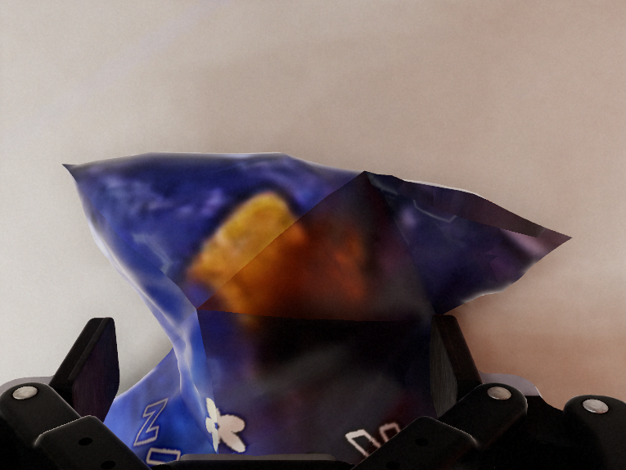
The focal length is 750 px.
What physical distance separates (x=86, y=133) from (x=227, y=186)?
0.086 metres

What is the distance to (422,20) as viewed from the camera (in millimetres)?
240

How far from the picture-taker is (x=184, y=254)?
0.535 feet

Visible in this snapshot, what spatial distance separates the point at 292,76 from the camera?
0.240 m

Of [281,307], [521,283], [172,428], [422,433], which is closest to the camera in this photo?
[422,433]

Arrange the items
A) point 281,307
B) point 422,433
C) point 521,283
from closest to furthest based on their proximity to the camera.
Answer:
point 422,433
point 281,307
point 521,283

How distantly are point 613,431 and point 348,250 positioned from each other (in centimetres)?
6.8

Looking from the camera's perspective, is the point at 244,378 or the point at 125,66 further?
the point at 125,66

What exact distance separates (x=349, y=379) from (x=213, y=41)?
12.0 centimetres

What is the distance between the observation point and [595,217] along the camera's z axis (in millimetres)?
235

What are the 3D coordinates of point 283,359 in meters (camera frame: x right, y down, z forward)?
(-0.007, 0.028, 0.168)

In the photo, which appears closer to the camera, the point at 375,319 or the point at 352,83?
the point at 375,319

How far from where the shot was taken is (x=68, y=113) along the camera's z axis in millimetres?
240

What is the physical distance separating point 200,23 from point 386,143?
71 millimetres

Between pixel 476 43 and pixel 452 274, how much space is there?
0.287ft

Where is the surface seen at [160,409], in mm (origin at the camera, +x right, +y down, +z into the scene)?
(-39, 45, 195)

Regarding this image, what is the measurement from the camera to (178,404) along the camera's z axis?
0.624 ft

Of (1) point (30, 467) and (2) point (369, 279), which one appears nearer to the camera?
(1) point (30, 467)

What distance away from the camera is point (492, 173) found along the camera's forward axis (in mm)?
237

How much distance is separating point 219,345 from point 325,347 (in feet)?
0.091

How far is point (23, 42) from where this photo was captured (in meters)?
0.242

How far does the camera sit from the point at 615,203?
0.236 m

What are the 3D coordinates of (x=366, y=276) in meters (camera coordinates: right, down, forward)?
(0.013, 0.010, 0.180)
